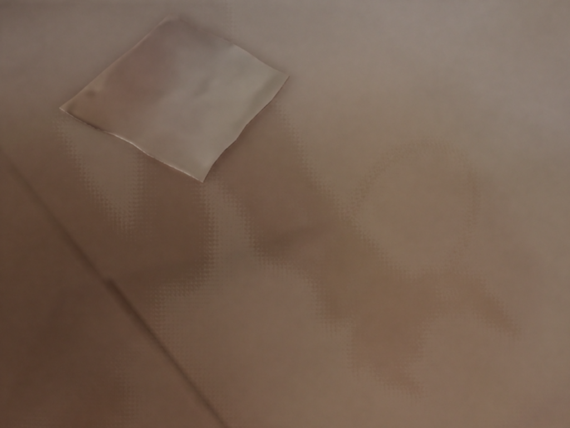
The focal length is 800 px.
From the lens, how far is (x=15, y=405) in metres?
0.35

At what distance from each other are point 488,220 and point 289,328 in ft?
0.42

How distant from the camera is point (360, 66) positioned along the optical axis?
0.47 meters

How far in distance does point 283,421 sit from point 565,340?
15.0cm

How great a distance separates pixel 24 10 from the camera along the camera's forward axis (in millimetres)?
461

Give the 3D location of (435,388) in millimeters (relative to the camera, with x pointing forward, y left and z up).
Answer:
(382, -72, -84)

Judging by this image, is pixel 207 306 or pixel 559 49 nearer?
pixel 207 306

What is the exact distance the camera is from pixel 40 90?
0.44 metres

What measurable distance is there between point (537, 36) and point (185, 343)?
0.30m

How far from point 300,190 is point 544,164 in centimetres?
14.3

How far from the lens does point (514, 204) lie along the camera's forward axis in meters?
0.44

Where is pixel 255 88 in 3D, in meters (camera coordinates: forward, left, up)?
(0.452, 0.017, 0.071)

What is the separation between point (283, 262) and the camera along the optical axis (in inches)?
15.92

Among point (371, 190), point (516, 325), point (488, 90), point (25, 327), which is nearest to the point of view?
point (25, 327)

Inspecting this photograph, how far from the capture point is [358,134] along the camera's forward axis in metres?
0.45

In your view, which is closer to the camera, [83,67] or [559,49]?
[83,67]

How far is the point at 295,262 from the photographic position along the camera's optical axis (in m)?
0.41

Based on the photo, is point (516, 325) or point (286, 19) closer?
point (516, 325)

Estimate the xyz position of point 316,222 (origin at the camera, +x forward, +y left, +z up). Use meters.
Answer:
(0.418, -0.016, -0.005)

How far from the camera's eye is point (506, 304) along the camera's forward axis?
40.9 centimetres

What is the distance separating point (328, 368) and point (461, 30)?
237 mm

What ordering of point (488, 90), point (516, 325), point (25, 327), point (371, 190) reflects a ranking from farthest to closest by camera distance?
point (488, 90)
point (371, 190)
point (516, 325)
point (25, 327)

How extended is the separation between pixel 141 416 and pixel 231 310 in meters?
0.07
